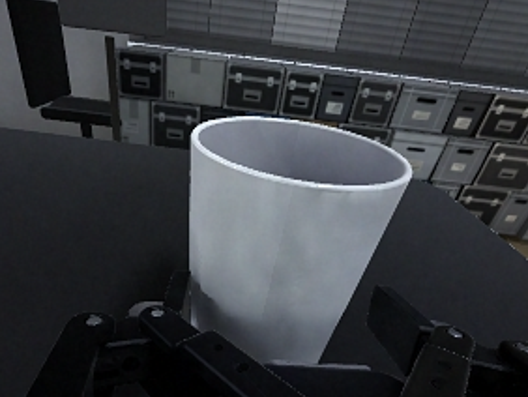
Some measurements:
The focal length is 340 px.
The arm's lateral step to align the jaws with the spot at (x=311, y=126) is 0.7 inches right.
To bring the tool in line with the spot at (x=321, y=132), nudge it right.
The side offset from the fingertips to the spot at (x=60, y=169) works out to 8.4 inches left.
In the eye-in-hand camera, the up/down gap between the gripper's aim and the spot at (x=311, y=126) is 3.0 inches up.
Along the tool axis, the spot at (x=311, y=126) sits beyond the tool tip by 0.7 inches.
